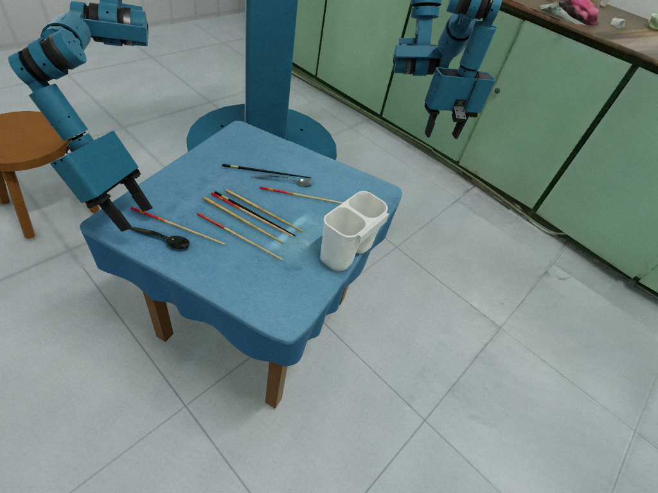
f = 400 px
Q1. How far off is the black spoon seen at 181,242 from whoever took this picture? Use a full sentence.
A1. The z-distance from the camera to the black spoon seen at 181,242 is 86.2 cm.

Q2. Give me the depth of the spot at 387,119. Use a full sentence.
A2. The spot at 387,119 sits 222.6 cm from the camera.

Q3. Along the viewing direction, how far away is the spot at 232,321? Use a full sentence.
A3. In camera coordinates, the spot at 232,321 has a depth of 79.0 cm.

